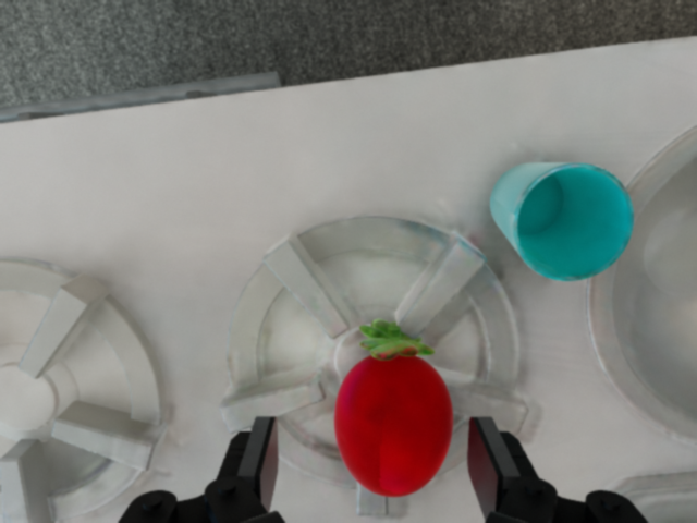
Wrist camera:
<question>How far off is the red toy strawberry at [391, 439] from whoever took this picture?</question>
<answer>21.2 centimetres.</answer>
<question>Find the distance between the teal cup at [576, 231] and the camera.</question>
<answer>23.2 centimetres.</answer>
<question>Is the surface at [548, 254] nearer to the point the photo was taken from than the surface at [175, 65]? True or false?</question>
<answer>True.</answer>
